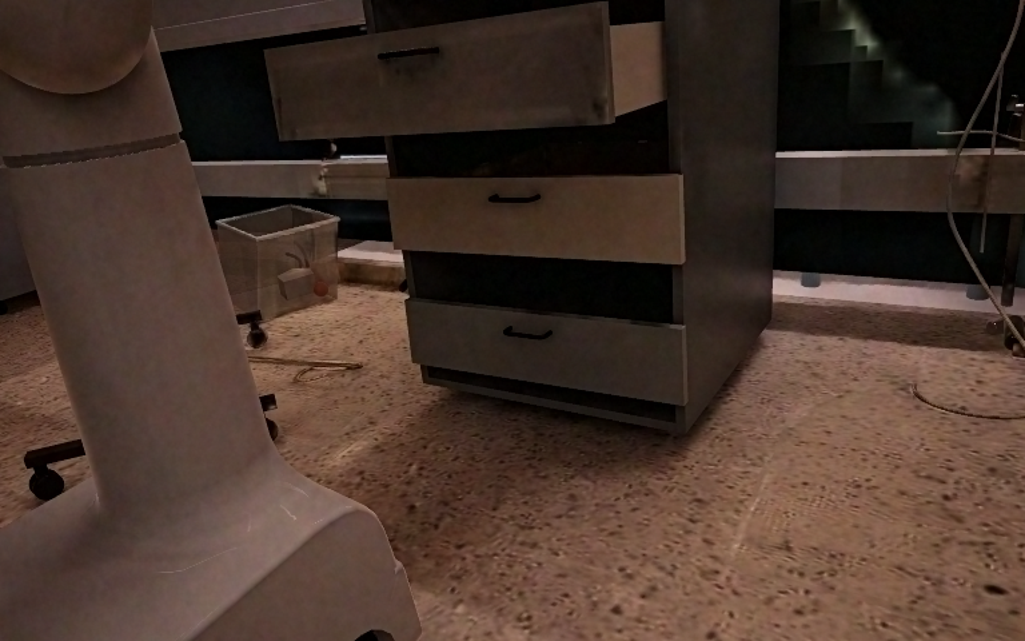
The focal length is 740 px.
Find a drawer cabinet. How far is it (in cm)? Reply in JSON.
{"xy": [449, 71], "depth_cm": 100.1}
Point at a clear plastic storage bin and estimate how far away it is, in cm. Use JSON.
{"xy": [292, 275], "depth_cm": 225.8}
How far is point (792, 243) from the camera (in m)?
1.780
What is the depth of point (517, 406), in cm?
156.9
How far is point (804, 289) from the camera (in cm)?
206.0
